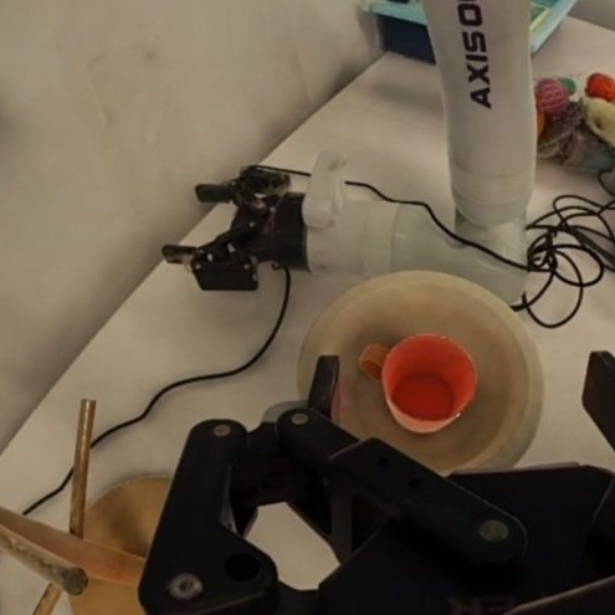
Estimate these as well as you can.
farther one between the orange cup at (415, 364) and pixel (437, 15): orange cup at (415, 364)
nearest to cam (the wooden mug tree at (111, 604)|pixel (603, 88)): wooden mug tree at (111, 604)
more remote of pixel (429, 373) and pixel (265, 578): pixel (429, 373)
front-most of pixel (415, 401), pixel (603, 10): pixel (415, 401)
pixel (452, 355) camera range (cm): 30.5
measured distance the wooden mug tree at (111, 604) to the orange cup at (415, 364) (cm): 30.2
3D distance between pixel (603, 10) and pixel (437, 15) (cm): 96.6
